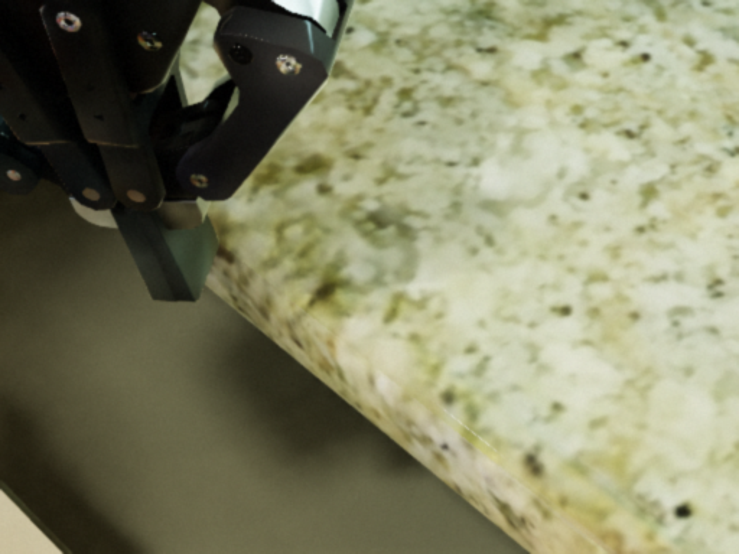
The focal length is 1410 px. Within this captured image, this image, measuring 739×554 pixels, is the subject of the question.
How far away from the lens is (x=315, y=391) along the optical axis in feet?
1.865

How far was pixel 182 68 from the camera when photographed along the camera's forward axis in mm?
445

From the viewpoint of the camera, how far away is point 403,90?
434mm

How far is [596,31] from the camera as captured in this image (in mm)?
450

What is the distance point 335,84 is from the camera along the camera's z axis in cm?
43.7

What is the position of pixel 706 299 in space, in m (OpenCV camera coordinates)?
(0.089, 0.006, 0.373)

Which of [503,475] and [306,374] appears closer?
[503,475]

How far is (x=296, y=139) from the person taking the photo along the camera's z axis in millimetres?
421

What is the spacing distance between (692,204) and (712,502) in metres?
0.099

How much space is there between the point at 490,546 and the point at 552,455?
18.5cm

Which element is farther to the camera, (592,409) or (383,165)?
(383,165)

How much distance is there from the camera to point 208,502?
0.535 meters

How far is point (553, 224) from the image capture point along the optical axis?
15.49 inches

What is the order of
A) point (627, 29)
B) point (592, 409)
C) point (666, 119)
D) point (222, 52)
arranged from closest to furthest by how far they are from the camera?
point (222, 52) → point (592, 409) → point (666, 119) → point (627, 29)

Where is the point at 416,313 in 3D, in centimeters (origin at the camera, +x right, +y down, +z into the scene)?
(1.2, 1.0, 37.4)

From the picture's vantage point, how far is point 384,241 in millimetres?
392

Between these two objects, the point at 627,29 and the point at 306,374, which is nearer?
the point at 627,29

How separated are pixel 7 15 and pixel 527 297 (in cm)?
15.6

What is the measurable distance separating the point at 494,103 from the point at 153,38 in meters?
0.163

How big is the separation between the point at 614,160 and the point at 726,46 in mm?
65

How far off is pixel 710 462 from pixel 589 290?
6.0 cm

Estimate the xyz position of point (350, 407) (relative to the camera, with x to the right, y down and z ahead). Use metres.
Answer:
(-0.008, 0.052, 0.562)

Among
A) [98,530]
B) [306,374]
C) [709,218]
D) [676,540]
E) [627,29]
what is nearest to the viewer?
[676,540]
